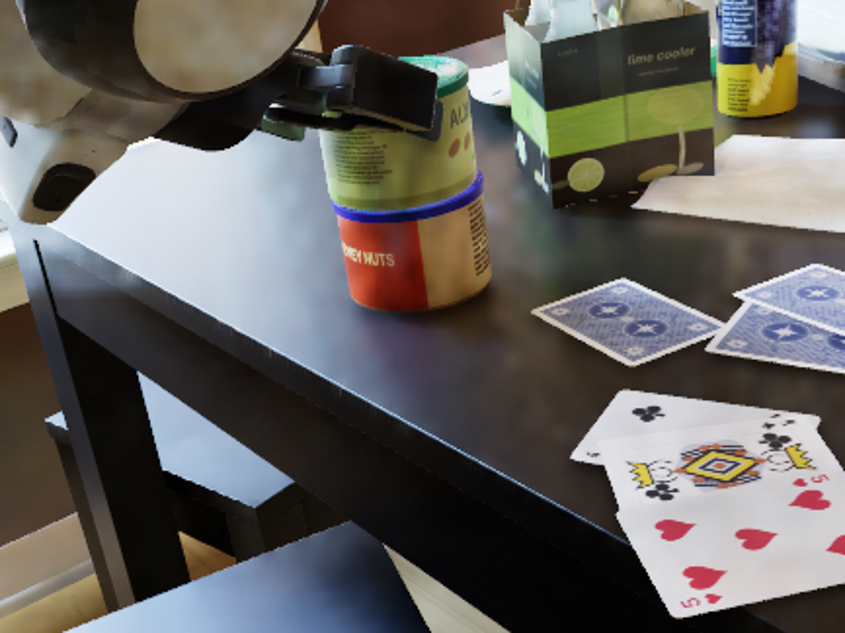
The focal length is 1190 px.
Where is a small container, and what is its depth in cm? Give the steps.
Pixel: (408, 260)
Edge pixels: (345, 268), (487, 249)
Apparent size = sqrt((487 - 345)**2 + (268 - 249)**2) = 143 px
Real size ~ 8.2 cm
Distance = focal length * real size / apparent size = 1190 * 8.2 / 143 = 68.2 cm
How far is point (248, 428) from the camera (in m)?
0.76
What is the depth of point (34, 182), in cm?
49.9
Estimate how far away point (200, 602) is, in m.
0.93
